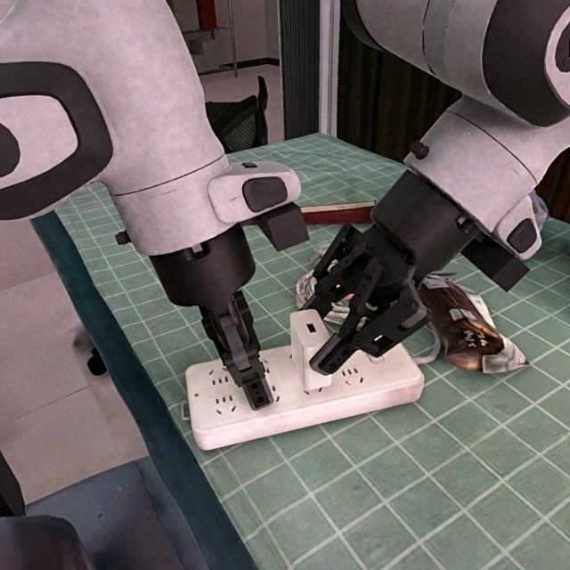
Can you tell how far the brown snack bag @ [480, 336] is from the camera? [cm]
50.3
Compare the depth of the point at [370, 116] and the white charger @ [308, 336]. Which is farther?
point at [370, 116]
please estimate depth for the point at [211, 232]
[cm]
32.9
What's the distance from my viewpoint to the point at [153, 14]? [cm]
28.5
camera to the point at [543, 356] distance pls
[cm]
52.6
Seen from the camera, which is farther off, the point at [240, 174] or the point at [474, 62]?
point at [240, 174]
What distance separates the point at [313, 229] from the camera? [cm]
79.9
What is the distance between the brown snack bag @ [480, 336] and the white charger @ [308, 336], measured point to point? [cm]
21.0
